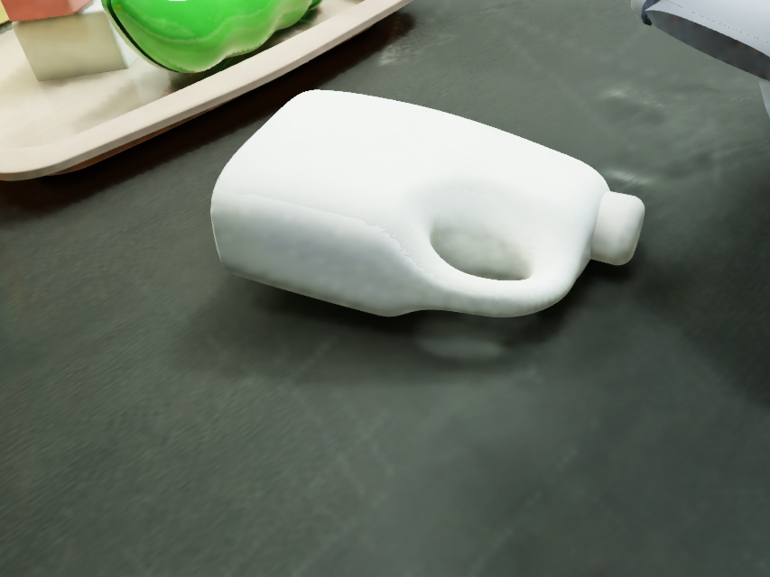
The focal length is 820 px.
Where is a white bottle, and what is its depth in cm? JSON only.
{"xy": [347, 187], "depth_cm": 13.4}
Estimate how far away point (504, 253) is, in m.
0.137
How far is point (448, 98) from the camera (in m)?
0.216
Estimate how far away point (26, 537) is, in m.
0.125
